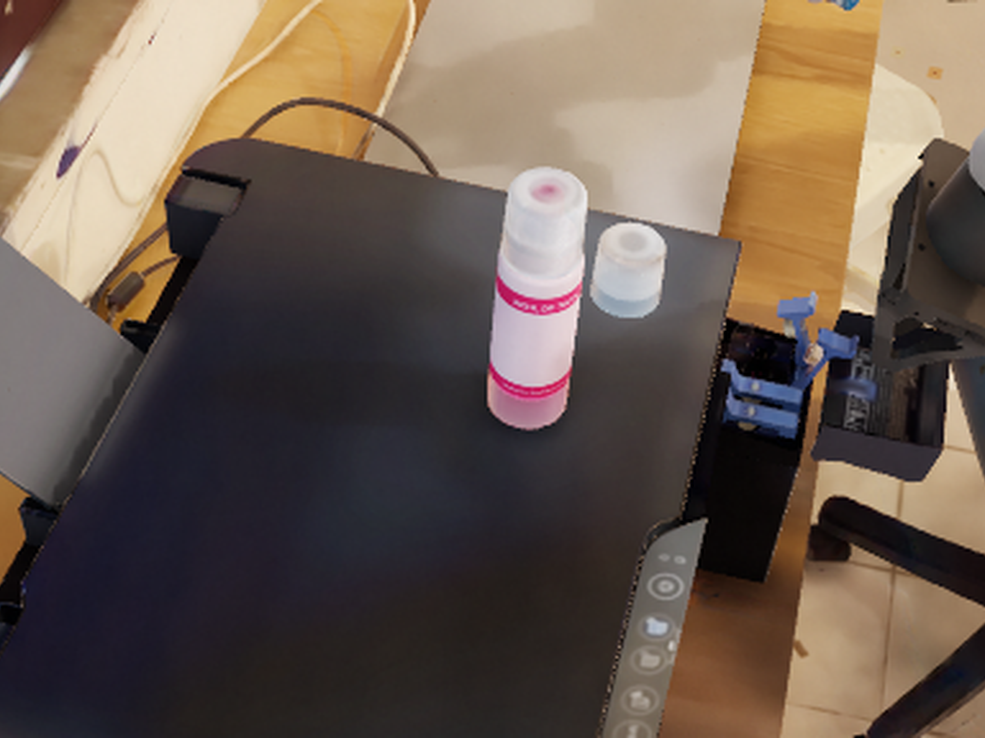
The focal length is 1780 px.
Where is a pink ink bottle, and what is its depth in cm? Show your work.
Pixel: (534, 393)
Opposite edges: (493, 337), (574, 344)
Apparent span = √((574 − 493)² + (344 − 337)²) = 81 px
True span ≈ 3.6 cm
Distance from the camera = focal length × true span / apparent span = 1780 × 3.6 / 81 = 79.1 cm
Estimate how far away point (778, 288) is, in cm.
117.1
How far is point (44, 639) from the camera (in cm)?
72.5
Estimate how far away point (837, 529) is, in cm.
202.4
